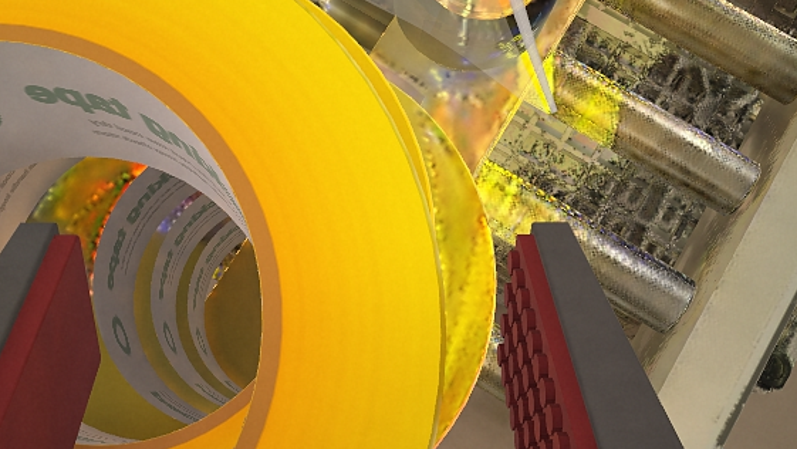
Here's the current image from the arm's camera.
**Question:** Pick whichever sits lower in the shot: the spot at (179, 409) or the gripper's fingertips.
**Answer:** the spot at (179, 409)

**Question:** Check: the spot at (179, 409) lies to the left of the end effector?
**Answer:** yep

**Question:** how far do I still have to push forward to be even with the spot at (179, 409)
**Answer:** about 8.0 cm

